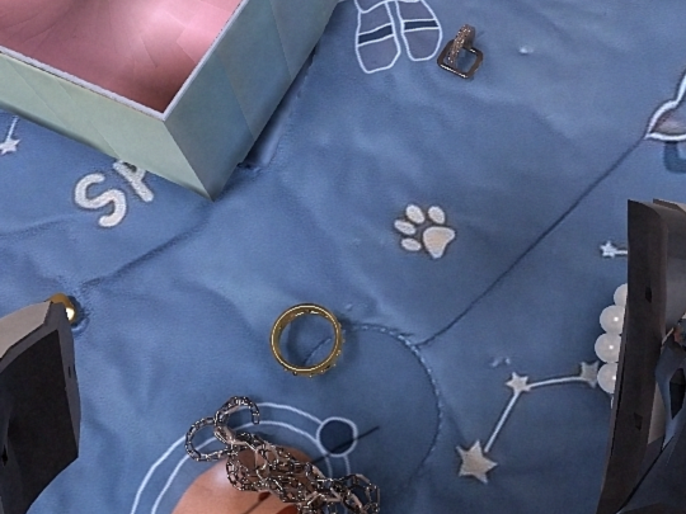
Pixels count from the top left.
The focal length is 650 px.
To center the gripper's aim on the brown accessory at pixel (464, 37), which vertical direction in the camera picture?
Answer:
up
Where does the brown accessory at pixel (464, 37) sit laterally compared with the fingertips, in inches? Number only. Count right as positive.
Answer:
1.3
How should the jaws travel relative to themselves to get to pixel (598, 353), in inches? Number only. Positive means right and up and forward.
Answer:
2.9, -1.8, 3.5
